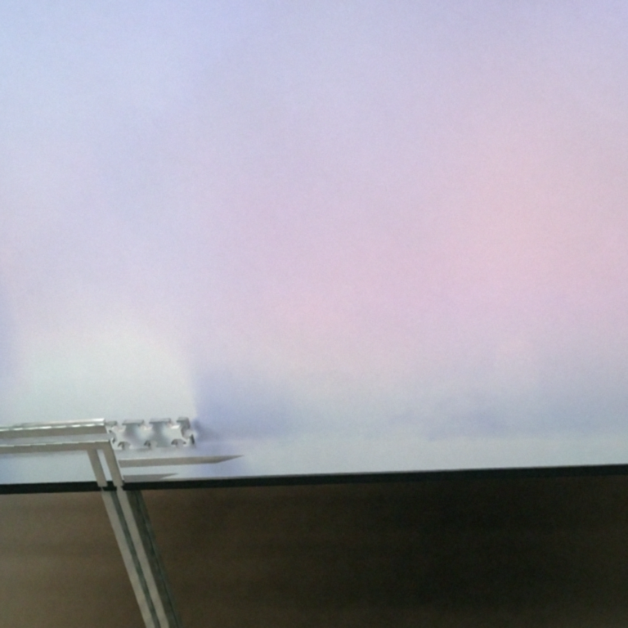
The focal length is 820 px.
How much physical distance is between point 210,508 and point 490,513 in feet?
2.22

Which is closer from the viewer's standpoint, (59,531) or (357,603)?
(357,603)

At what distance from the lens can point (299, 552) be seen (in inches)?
70.88

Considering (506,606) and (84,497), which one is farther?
(84,497)

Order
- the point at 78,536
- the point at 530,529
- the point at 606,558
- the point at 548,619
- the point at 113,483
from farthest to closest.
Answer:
the point at 78,536, the point at 530,529, the point at 606,558, the point at 548,619, the point at 113,483

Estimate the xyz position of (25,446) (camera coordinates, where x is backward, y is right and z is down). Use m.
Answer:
(-0.868, -0.304, 0.139)

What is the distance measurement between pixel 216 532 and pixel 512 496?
0.68m

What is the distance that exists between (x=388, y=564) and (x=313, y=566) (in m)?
0.16

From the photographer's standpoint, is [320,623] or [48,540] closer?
[320,623]

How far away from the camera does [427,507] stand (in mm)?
1866

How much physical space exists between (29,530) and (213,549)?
0.53 meters

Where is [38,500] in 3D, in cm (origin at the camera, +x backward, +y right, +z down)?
(-220.0, -73.5, 49.7)

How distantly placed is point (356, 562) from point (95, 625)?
0.55 meters

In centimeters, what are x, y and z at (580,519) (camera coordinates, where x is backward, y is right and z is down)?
(-173.3, 56.0, 43.3)

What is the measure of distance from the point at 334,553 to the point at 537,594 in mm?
436

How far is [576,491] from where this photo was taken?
1.82m

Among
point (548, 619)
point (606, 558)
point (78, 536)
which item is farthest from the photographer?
point (78, 536)

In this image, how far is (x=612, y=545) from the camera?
5.390 ft

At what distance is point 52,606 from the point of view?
1.78 m

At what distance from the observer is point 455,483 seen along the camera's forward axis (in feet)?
6.33

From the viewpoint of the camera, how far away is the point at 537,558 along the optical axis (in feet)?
5.41

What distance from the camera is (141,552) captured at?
0.90 metres

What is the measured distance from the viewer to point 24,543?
2.02 m
